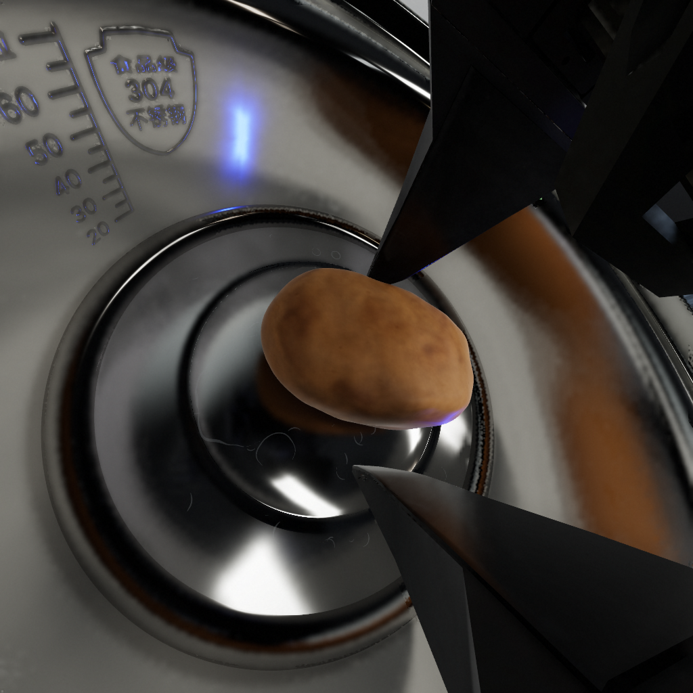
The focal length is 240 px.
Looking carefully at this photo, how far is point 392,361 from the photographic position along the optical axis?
0.074m

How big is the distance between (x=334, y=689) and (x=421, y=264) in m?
0.137

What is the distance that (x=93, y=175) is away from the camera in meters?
0.070

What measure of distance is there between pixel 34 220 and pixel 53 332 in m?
0.032

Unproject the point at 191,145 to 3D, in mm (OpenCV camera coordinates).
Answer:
(-58, -75, 89)

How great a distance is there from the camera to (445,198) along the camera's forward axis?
0.249 ft

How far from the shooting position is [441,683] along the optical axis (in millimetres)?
65

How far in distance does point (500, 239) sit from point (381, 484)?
0.456 feet

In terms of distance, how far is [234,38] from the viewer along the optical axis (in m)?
0.073

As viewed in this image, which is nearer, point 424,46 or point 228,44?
point 228,44

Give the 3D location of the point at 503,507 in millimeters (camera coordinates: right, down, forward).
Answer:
(35, 36, 54)

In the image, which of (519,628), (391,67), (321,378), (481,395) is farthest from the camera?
(481,395)

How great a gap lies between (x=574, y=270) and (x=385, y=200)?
103mm

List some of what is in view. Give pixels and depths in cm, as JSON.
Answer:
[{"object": "orange brown potato", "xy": [336, 334], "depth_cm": 7.3}]

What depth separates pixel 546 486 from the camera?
0.103 meters

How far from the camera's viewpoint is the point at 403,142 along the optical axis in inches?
4.56

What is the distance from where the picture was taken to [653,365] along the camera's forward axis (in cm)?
9.1

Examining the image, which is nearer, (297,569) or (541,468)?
(297,569)
